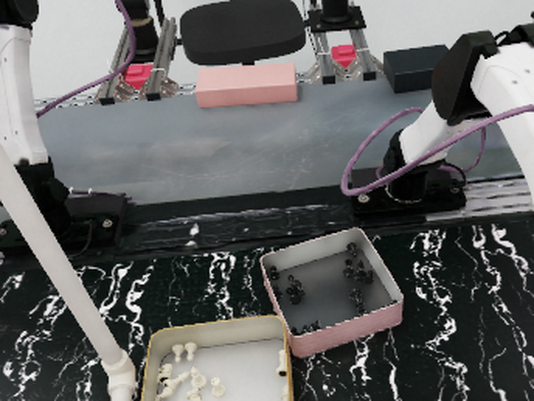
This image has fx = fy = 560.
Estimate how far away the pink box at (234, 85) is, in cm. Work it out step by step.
Physical size ~ 21.9 cm
Edges: (195, 88), (296, 81)
Size in pixels = sqrt((296 - 195)**2 + (88 - 81)**2) = 101 px
Depth = focal length * physical size / size in pixels = 560 * 21.9 / 101 = 121.4 cm
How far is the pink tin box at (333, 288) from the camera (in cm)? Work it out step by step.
Physical size ~ 18.3 cm
Edges: (274, 309), (387, 270)
Size in pixels = sqrt((387 - 274)**2 + (309 - 270)**2) = 120 px
Depth = focal length * physical size / size in pixels = 560 * 18.3 / 120 = 85.4 cm
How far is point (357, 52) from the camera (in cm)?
137.3
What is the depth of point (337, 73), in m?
1.319
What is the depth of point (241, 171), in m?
1.096
